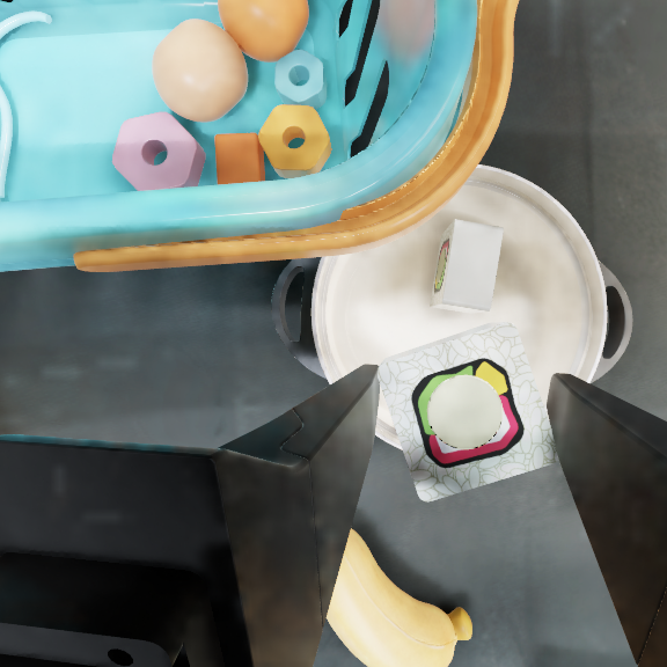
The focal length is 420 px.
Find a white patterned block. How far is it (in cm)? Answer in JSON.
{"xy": [457, 429], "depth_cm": 10.5}
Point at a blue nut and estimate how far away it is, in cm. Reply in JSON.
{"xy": [314, 90], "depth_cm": 20.2}
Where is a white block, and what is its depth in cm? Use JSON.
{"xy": [471, 283], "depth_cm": 18.0}
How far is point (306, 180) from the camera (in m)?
0.094
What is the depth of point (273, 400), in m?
0.218
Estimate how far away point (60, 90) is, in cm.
21.2
